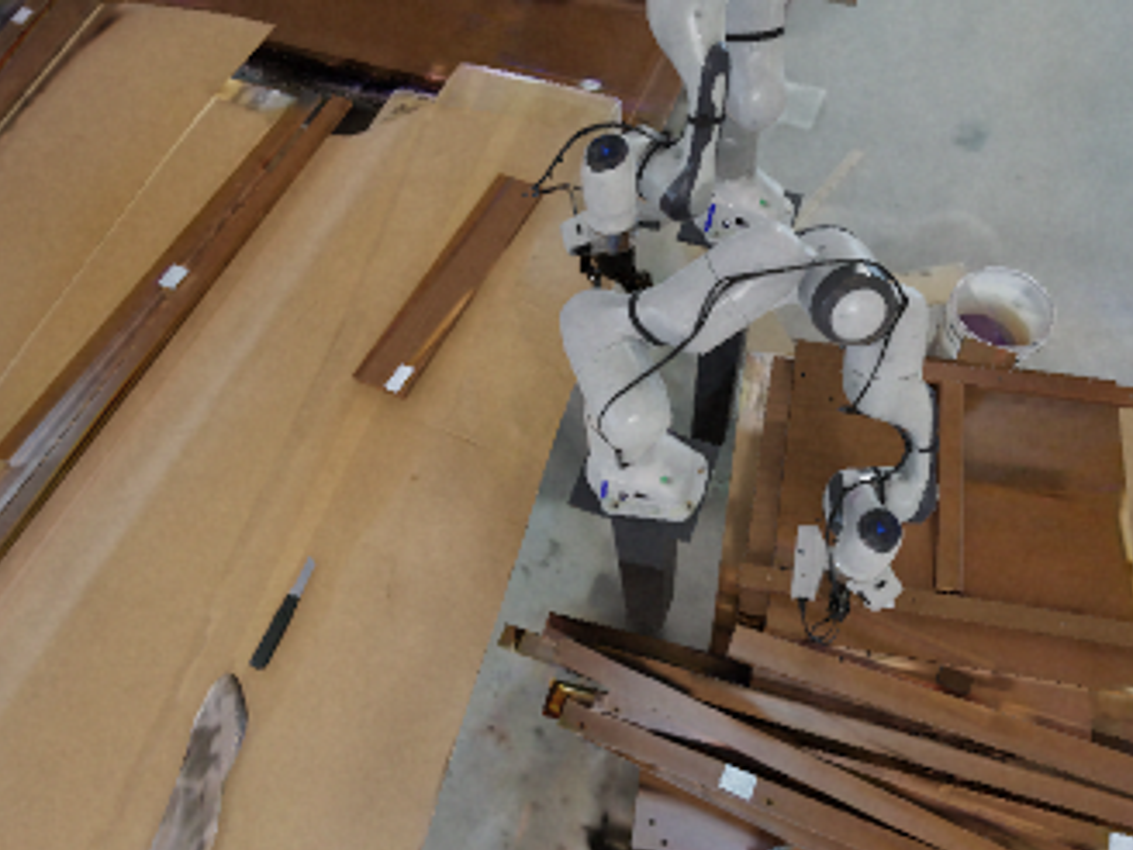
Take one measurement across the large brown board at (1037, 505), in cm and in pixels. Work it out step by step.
Actual span ≈ 34.5 cm
Edge pixels: (964, 503), (1129, 508)
Span in pixels = √((1129 − 964)² + (508 − 503)²) = 165 px
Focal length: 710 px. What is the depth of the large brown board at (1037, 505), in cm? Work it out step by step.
Depth = focal length × actual span / span in pixels = 710 × 34.5 / 165 = 148.5 cm
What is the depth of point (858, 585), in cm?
120.4
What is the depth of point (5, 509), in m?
1.49
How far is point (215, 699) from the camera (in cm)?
117.5
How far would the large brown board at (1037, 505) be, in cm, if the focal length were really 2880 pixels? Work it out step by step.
Depth = focal length × actual span / span in pixels = 2880 × 34.5 / 165 = 602.2 cm
